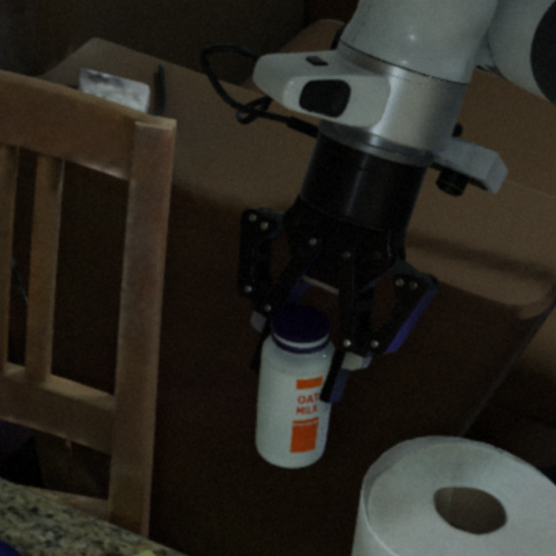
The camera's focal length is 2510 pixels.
Input: Taking the point at (395, 477) as the reference, how far behind it is the point at (115, 99) in depth?
Output: The point at (115, 99) is farther by 1.33 m.
Input: Taking the white bottle at pixel (282, 369) as the reference, how far behind it is the wooden chair at pixel (4, 384) in depth?
Output: The wooden chair at pixel (4, 384) is farther by 0.86 m.
Input: Taking the point at (431, 133) as the reference, how far behind it is the point at (30, 463) in depth?
Output: The point at (30, 463) is farther by 1.90 m.
Input: Distance of the point at (15, 480) from the lens?
Output: 3.46 m, roughly.
Input: distance camera the point at (507, 115)
Output: The depth is 3.44 m.
Input: The point at (527, 425) — depth?
Output: I'd say 3.16 m.
